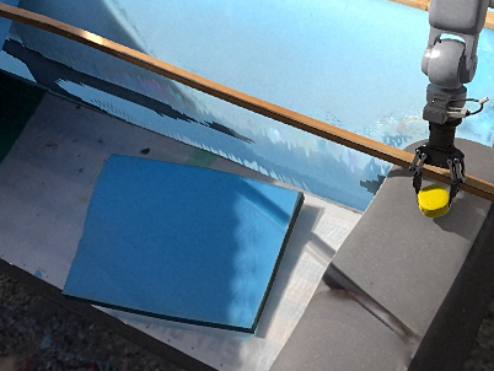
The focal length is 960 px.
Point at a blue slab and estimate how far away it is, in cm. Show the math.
Location: (224, 240)
Opposite edges: (83, 221), (280, 265)
Size in pixels = √((280 − 83)² + (265 − 221)²) = 202 px
Physical size ≈ 54.7 cm
Depth = focal length × physical size / size in pixels = 960 × 54.7 / 202 = 260.0 cm
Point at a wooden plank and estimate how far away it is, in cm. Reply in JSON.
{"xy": [138, 58], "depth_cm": 229.8}
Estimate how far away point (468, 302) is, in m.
2.11
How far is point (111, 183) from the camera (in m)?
2.57
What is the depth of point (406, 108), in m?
2.07
